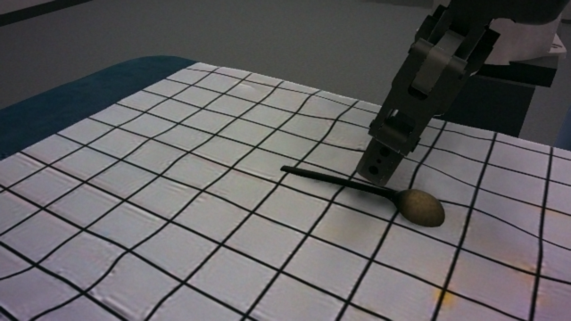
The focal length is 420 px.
In this image, the depth of the surface at (442, 53) is roughly nineteen centimetres.
The camera is separated from the black spoon seen at (407, 201) by thirty-one centimetres.
The distance from the camera to the surface at (558, 30) comes out to sixty centimetres.
In camera coordinates, the surface at (430, 94) has a depth of twenty centimetres.
The surface at (404, 99) appears at a camera distance of twenty-one centimetres.
The scene depth at the surface at (457, 35) is twenty-one centimetres.
Measured from the camera, the surface at (412, 90) is twenty-one centimetres away.
